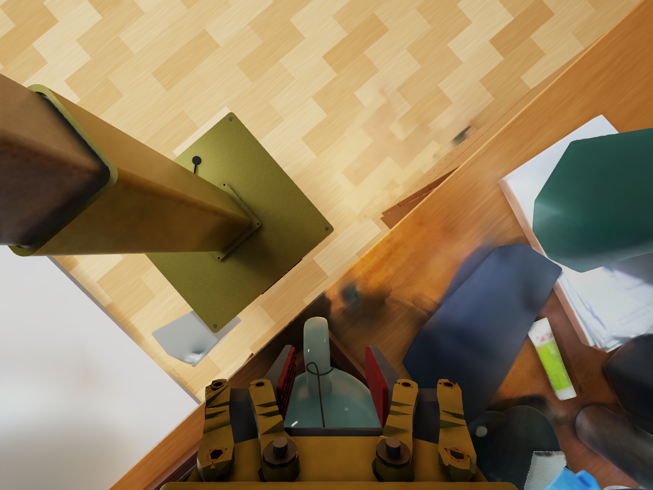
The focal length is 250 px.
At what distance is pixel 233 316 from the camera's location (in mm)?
794

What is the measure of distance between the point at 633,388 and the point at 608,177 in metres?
0.248

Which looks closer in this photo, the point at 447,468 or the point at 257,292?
the point at 447,468

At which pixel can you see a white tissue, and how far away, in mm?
[542,460], 271 mm

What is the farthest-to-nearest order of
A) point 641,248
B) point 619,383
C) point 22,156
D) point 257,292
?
point 257,292 > point 619,383 > point 641,248 > point 22,156

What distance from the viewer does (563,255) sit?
270mm

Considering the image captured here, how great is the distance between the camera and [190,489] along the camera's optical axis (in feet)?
0.206

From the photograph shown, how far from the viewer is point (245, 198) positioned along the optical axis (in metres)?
0.800

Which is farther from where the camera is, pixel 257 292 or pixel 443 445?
pixel 257 292

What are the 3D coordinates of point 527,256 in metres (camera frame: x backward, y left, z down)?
(-0.307, -0.243, 0.014)

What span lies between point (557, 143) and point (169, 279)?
943 mm

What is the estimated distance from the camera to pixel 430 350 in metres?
0.303

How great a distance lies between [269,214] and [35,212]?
1.860 feet

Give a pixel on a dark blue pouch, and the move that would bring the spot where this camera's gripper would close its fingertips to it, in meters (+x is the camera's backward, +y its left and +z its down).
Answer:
(488,346), offset (-0.121, -0.192, 0.038)

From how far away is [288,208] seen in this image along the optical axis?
80.1 centimetres

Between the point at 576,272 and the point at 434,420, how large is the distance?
333mm

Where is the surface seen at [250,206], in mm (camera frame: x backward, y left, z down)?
(-799, 240, -120)

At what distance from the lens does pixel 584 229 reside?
26.7 centimetres

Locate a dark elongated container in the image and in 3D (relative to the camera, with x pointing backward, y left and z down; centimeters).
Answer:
[621,446], at (-27.4, -31.8, 21.7)

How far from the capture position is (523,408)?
0.306 metres
